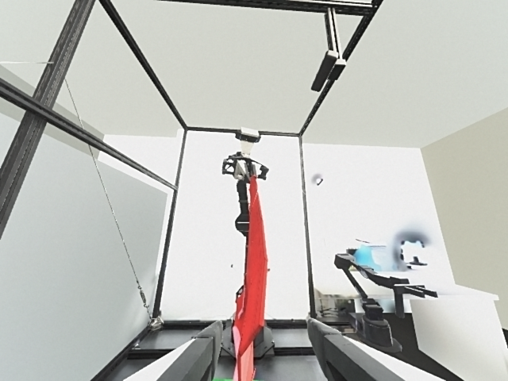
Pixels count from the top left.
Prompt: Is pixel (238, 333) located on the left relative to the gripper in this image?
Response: Yep.

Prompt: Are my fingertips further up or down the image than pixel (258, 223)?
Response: Down.

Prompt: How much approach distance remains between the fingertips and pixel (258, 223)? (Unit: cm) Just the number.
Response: 17.0

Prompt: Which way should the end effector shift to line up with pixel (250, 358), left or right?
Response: left

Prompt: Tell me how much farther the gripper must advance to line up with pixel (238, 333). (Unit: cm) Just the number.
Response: 34.1

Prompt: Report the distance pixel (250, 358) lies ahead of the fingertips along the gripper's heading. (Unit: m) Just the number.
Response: 0.165

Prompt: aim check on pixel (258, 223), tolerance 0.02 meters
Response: Nope.

